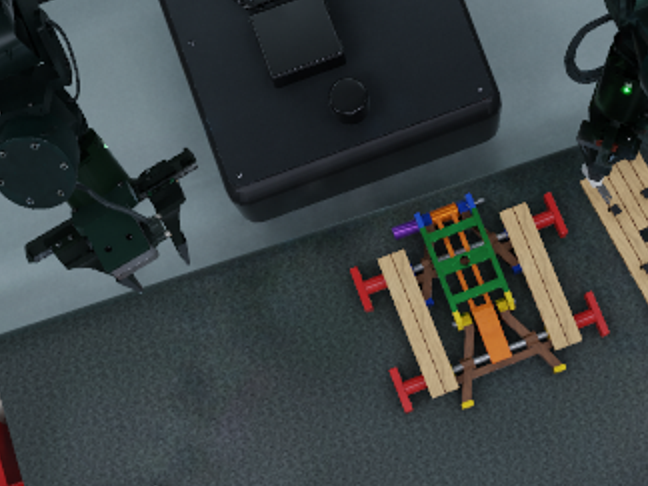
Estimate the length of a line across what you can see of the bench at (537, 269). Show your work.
Actual span ≈ 16.4 cm
Edge pixels: (512, 208), (569, 345)
Span in pixels = √((569 - 512)² + (345 - 208)²) = 148 px
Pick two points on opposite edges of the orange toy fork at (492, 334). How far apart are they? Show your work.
Actual span ≈ 6.2 cm
Edge pixels: (481, 306), (502, 359)
Span in pixels = √((502 - 481)² + (359 - 306)²) = 57 px
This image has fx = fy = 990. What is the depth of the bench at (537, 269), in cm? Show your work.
Distance = focal length · actual span / span in pixels = 990 · 16.4 / 148 = 109.7 cm
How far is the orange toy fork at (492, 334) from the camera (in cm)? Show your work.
Distance = focal length · actual span / span in pixels = 990 · 6.2 / 57 = 107.7 cm
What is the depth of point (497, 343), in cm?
107.6
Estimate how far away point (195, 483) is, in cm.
108.6
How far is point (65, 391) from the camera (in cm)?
110.0
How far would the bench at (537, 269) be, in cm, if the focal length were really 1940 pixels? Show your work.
Distance = focal length · actual span / span in pixels = 1940 · 16.4 / 148 = 215.0 cm
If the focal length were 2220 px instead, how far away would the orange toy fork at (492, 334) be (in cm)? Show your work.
Distance = focal length · actual span / span in pixels = 2220 · 6.2 / 57 = 241.5 cm
